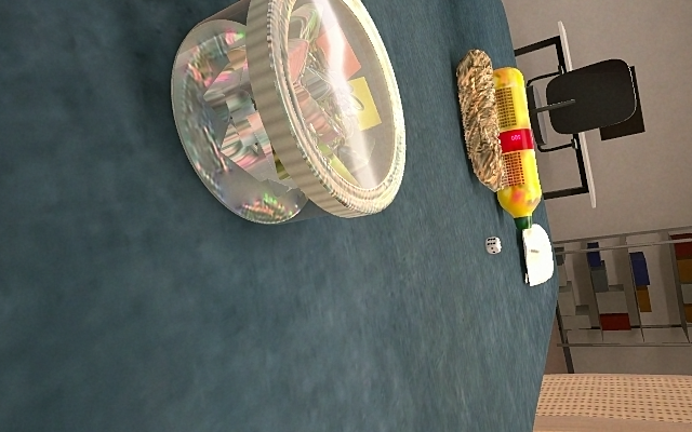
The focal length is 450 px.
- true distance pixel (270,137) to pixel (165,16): 8 cm
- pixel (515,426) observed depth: 55 cm
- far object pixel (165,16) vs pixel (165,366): pixel (165,16)
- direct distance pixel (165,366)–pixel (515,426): 51 cm
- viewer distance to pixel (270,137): 15 cm
